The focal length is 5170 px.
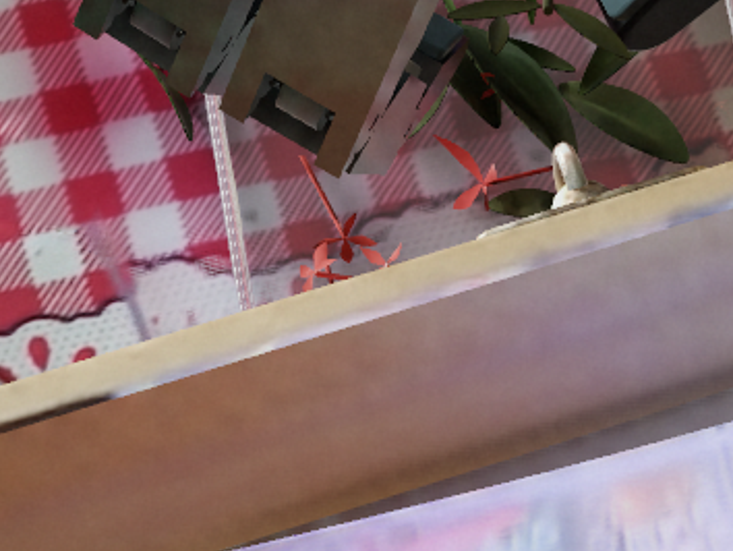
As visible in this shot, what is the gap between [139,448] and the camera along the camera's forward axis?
3.034ft

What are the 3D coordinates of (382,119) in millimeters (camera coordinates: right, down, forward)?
(3, -29, 975)

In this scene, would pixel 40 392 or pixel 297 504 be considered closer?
pixel 40 392

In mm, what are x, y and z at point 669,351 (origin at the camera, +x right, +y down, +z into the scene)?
(56, 14, 962)

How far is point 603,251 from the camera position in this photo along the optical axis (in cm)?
91.7

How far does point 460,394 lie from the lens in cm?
94.9

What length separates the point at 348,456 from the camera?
956 millimetres

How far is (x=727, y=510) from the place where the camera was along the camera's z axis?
90.5cm

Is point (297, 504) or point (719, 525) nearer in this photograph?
point (719, 525)

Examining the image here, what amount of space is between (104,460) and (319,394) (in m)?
0.04

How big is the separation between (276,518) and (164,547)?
2.2 centimetres

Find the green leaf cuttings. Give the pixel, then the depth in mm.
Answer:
[522, 201], 1085 mm

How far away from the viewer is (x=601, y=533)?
90.7 centimetres

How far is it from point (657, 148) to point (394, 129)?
0.328 ft

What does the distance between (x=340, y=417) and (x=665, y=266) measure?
0.215 ft

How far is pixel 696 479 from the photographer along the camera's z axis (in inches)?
35.76

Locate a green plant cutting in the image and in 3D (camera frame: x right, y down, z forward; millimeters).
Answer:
(500, 7), at (27, -55, 1058)

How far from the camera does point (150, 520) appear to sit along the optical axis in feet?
3.12
